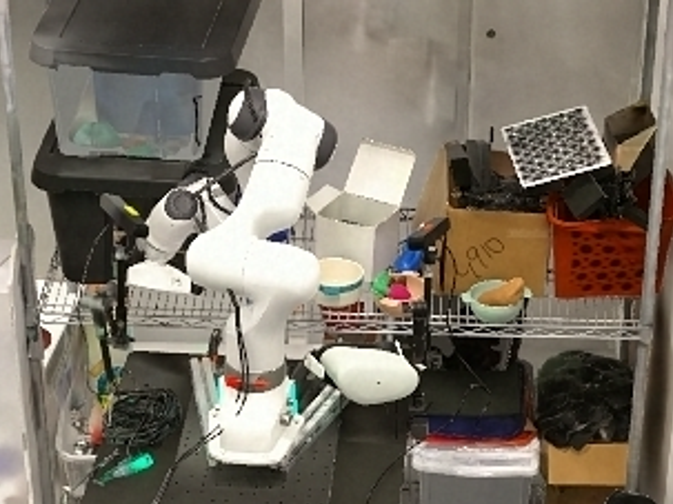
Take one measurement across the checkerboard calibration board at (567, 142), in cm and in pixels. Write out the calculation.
Physical size ≈ 20.0 cm
Endpoints: (511, 158), (599, 134)
Size in pixels = √((599 - 511)² + (158 - 134)²) = 91 px
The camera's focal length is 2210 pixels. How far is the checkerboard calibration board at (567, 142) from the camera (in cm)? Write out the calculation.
Distance from the camera = focal length · physical size / size in pixels = 2210 · 20.0 / 91 = 485.7 cm
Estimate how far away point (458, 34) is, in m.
5.608
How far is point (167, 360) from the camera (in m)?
4.583
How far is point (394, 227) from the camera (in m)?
4.963
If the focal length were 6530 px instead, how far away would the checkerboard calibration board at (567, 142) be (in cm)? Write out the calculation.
Distance from the camera = focal length · physical size / size in pixels = 6530 · 20.0 / 91 = 1435.2 cm
